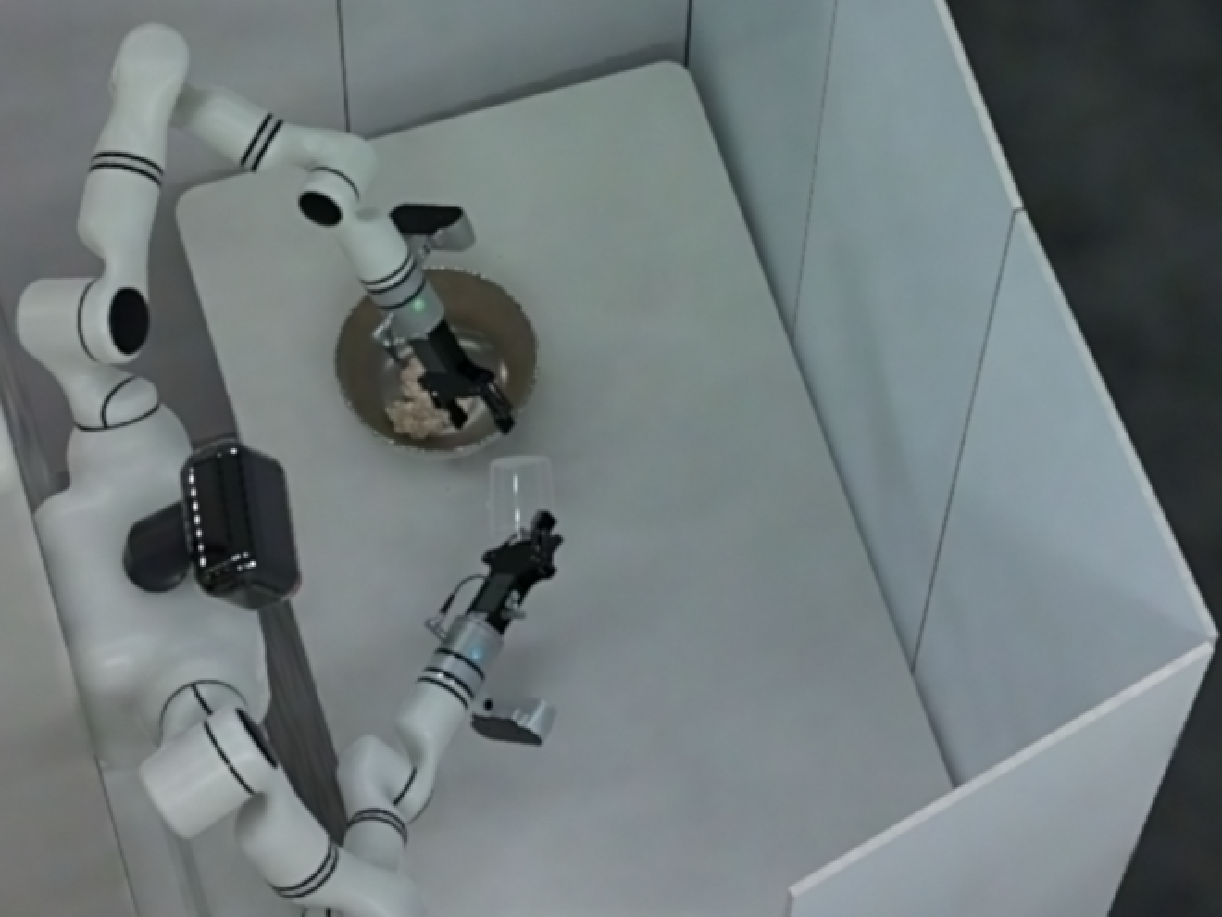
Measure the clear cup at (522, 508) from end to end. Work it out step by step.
Actual size ≈ 8.6 cm
Edge pixels: (522, 456), (522, 538)
Apparent size = 538 − 456 = 82 px
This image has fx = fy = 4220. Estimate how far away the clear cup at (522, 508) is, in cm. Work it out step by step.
Distance = focal length × actual size ÷ apparent size = 4220 × 8.6 ÷ 82 = 442.6 cm
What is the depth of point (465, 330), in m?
4.599
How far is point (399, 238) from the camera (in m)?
4.154
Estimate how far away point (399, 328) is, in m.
4.192
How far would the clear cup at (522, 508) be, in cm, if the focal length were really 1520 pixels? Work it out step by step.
Distance = focal length × actual size ÷ apparent size = 1520 × 8.6 ÷ 82 = 159.4 cm
